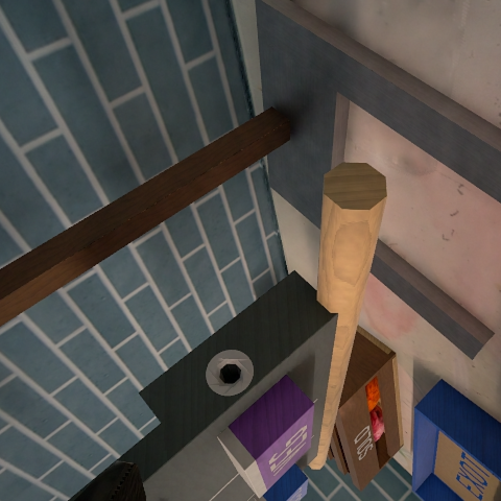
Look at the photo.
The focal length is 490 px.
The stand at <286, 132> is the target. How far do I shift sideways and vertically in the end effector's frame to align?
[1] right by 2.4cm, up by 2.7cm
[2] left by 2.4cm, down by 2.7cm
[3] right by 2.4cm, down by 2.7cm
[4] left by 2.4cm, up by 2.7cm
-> [2]
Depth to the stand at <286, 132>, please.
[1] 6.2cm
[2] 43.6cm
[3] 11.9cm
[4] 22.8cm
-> [2]
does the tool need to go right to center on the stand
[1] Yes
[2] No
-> [2]
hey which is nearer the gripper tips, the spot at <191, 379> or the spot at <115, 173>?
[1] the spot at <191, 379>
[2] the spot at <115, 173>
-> [1]
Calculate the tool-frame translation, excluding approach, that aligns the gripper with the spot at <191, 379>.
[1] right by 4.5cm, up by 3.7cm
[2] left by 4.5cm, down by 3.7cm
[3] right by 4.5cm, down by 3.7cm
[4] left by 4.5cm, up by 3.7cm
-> [2]
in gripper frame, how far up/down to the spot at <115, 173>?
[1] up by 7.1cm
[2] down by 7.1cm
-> [2]
